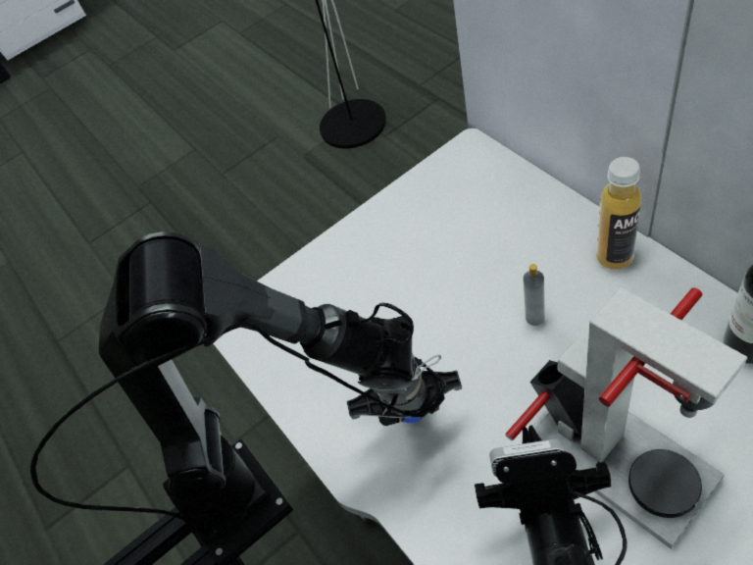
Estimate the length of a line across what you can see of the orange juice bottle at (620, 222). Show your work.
Real span: about 5.2 cm
Opposite edges: (599, 220), (638, 225)
Apparent span = sqrt((638 - 599)^2 + (225 - 220)^2) = 39 px
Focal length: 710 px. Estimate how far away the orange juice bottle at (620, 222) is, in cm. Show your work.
Distance from the camera = focal length * real span / apparent span = 710 * 5.2 / 39 = 94.7 cm
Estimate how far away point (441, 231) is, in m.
1.169
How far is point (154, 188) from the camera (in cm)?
253.3
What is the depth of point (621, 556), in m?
0.668
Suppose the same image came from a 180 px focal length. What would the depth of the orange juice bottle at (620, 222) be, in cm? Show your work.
Distance from the camera = focal length * real span / apparent span = 180 * 5.2 / 39 = 24.0 cm
